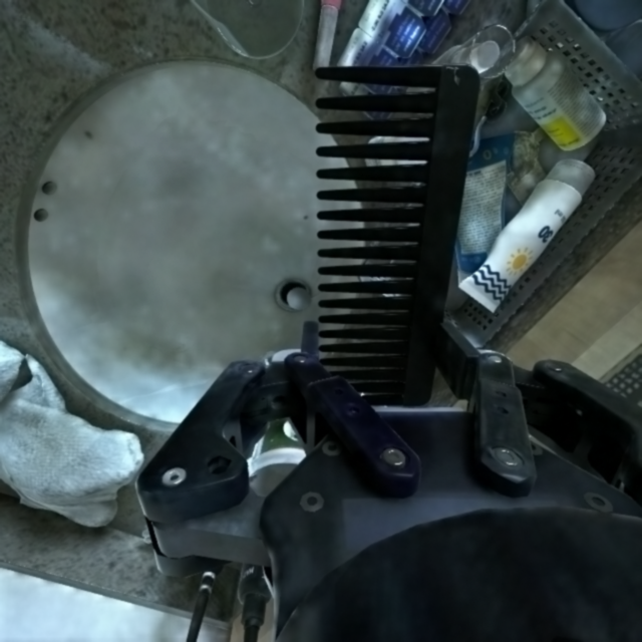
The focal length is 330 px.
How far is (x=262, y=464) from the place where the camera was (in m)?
0.329

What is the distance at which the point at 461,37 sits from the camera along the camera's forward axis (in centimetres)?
26.9

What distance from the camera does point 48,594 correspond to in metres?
0.447

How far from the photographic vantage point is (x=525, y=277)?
31.5 centimetres

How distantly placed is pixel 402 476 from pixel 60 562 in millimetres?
627

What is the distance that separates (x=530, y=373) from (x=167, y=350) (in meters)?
0.495

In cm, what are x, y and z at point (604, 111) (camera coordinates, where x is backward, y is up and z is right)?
(-27.4, 17.1, 23.2)

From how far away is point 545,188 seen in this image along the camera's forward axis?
11.39 inches

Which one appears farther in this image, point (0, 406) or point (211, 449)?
point (0, 406)

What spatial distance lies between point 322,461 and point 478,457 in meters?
0.036

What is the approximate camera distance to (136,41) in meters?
0.267

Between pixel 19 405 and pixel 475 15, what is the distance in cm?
59.0

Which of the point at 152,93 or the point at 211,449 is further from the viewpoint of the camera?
the point at 152,93

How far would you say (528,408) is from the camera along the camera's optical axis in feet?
0.396

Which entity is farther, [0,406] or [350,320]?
[0,406]

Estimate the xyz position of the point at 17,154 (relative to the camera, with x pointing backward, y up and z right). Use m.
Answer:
(-0.300, 0.149, -0.272)

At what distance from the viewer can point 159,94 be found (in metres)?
0.323
